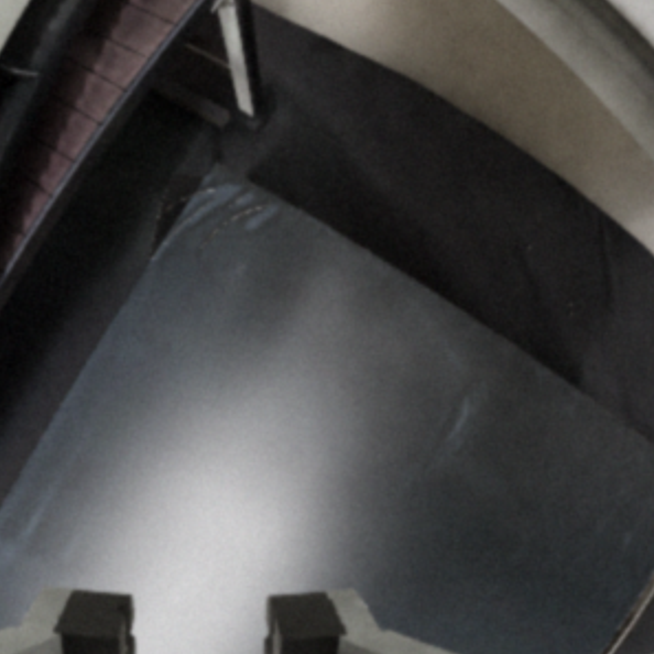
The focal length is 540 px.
Measured from the camera, point column 115, row 428 is 17.9 centimeters away.
A string stretched from point column 203, row 505 to point column 329, row 533 would measure 4.5 centimeters.
The camera depth at point column 223, row 390 is 18.3 centimeters.
The Euclidean distance from point column 463, row 73 to point column 113, row 353 measures 28.1 centimeters.
The image puts point column 329, row 533 at a depth of 18.2 centimeters.
